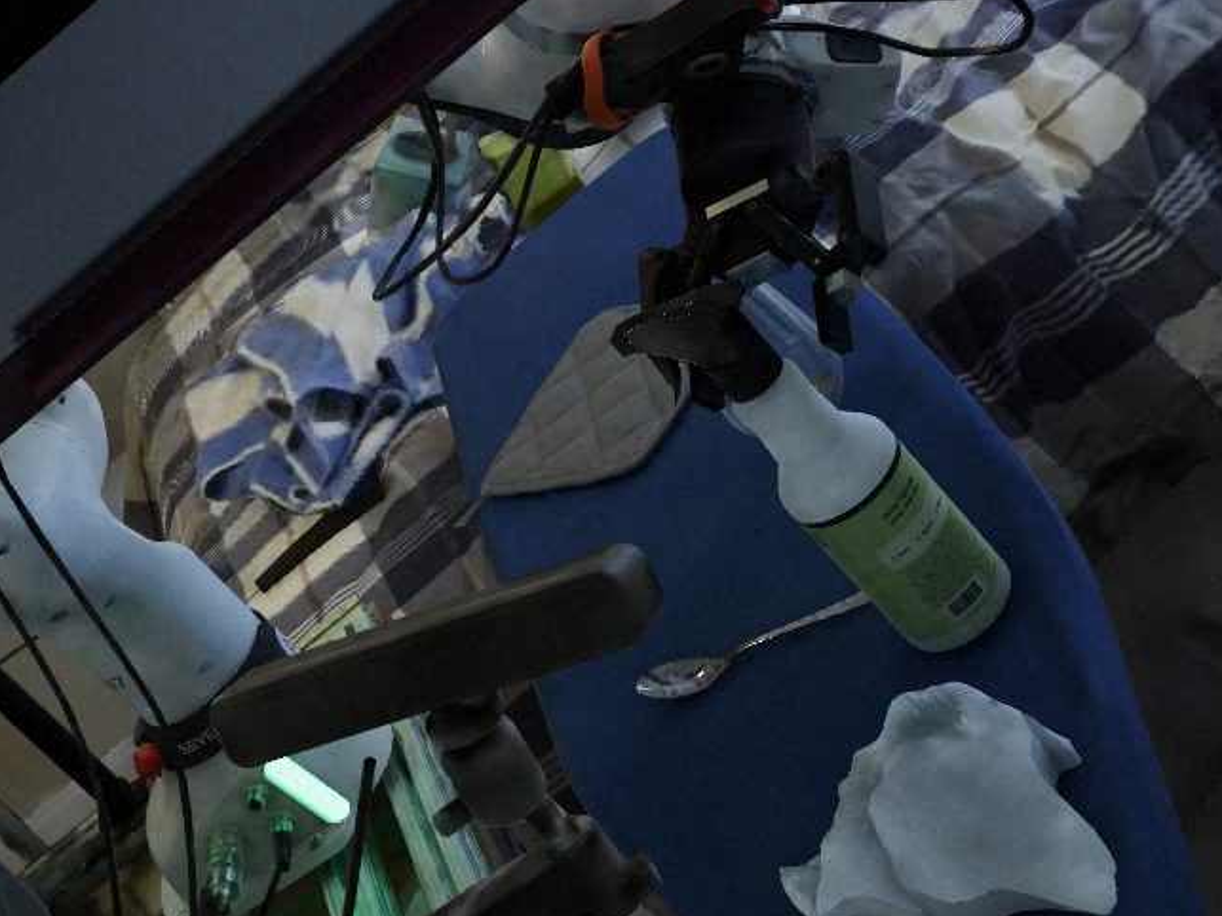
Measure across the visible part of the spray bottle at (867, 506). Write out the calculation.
Actual size ≈ 6.6 cm
Edge pixels: (822, 547), (918, 463)
Size in the image = √((918 − 822)² + (547 − 463)²) = 128 px
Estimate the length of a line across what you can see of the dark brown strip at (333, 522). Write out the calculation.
Actual size ≈ 17.9 cm
Edge pixels: (255, 585), (381, 485)
Size in the image = √((381 − 255)² + (585 − 485)²) = 161 px
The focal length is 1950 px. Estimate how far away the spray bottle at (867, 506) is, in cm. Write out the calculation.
Distance = focal length × actual size / size in the image = 1950 × 6.6 / 128 = 100.5 cm
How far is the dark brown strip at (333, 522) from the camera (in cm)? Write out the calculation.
Distance = focal length × actual size / size in the image = 1950 × 17.9 / 161 = 216.8 cm
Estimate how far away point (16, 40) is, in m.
0.498
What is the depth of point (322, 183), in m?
2.915
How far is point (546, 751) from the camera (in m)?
1.878
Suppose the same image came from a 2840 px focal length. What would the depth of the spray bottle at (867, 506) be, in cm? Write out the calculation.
Distance = focal length × actual size / size in the image = 2840 × 6.6 / 128 = 146.4 cm
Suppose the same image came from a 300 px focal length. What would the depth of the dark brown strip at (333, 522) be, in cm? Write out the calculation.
Distance = focal length × actual size / size in the image = 300 × 17.9 / 161 = 33.4 cm
